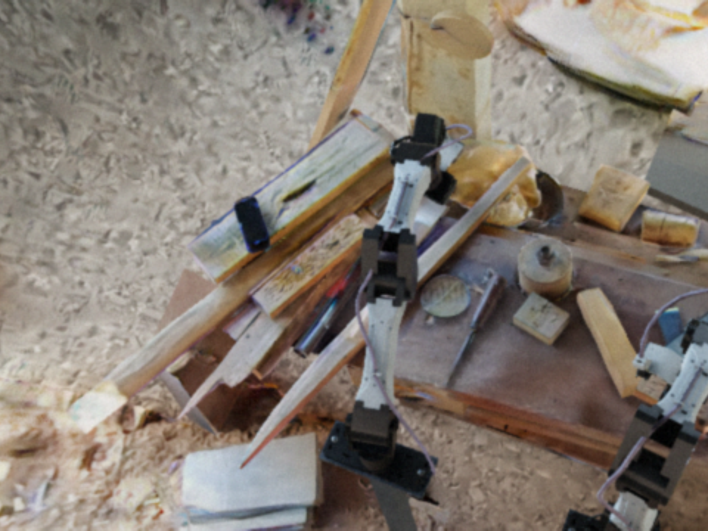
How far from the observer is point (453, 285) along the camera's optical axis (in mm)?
2189

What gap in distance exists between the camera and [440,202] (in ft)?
7.230

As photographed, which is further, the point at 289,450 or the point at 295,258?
the point at 289,450

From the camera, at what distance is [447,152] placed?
218.8cm

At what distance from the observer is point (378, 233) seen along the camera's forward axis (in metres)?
1.882

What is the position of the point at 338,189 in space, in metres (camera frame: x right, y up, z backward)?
(-0.032, 0.155, -2.231)

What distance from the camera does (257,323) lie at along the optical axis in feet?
7.089

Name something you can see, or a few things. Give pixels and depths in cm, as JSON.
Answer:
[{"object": "long thin wooden strip", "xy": [286, 409], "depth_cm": 208.7}, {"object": "large rough wooden plank", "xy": [363, 149], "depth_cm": 226.5}, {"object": "grey slabs", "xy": [283, 483], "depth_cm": 277.1}, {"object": "medium rough wooden plank", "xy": [335, 244], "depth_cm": 220.4}]

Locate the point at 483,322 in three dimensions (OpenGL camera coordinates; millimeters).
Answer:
(251, -110, -2129)

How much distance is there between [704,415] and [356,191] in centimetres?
81.1

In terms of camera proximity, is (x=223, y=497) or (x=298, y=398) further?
(x=223, y=497)

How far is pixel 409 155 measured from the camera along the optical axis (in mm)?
2006

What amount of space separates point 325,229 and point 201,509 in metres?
0.983

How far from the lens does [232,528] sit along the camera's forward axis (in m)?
2.795

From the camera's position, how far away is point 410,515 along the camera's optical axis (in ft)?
7.765

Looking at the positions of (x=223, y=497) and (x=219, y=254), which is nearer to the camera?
(x=219, y=254)

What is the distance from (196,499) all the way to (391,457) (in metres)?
0.986

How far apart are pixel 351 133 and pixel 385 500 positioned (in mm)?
757
